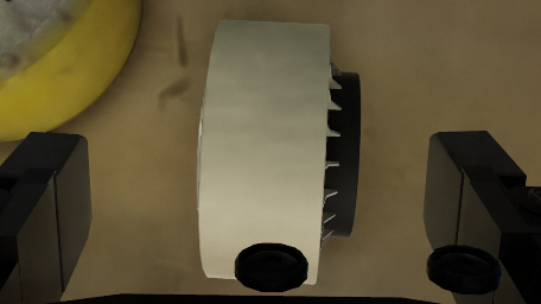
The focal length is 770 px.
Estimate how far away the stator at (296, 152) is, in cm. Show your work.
True size ≈ 3.8 cm
Edge pixels: (198, 148), (359, 156)
Apparent size = √((359 - 198)² + (156 - 148)²) = 161 px
Distance from the camera = focal length · true size / apparent size = 770 · 3.8 / 161 = 18.2 cm
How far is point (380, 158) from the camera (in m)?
0.233
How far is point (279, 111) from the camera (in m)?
0.168
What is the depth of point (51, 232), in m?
0.098
